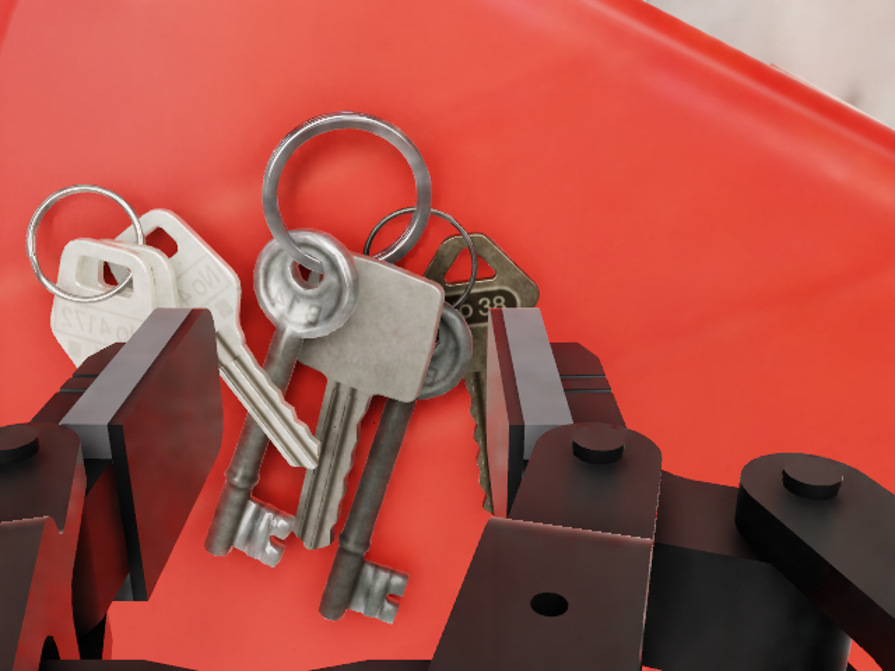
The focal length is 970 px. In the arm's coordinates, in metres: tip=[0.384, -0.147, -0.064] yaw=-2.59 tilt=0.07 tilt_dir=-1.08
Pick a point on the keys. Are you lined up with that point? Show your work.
Keys: pixel (374, 323)
Going straight down, the gripper lands at: (366, 316)
Offset right in the image ≈ 0.001 m
Offset up in the image ≈ -0.002 m
Image right, in the arm's axes = (cos(yaw), sin(yaw)) = (cos(-2.59), sin(-2.59)) = (-0.852, -0.524)
Image up, in the arm's axes = (-sin(yaw), cos(yaw)) = (0.524, -0.852)
Move = offset right × image right + offset up × image up = 0.001 × (-0.852, -0.524) + (-0.002) × (0.524, -0.852) = (-0.002, 0.001) m
Goal = tip + move = (0.384, -0.147) + (-0.002, 0.001) = (0.382, -0.146) m
Distance to move = √((-0.002)² + 0.001²) = 0.002 m
Lined up (within 0.02 m)? 0.002 < 0.02, so yes
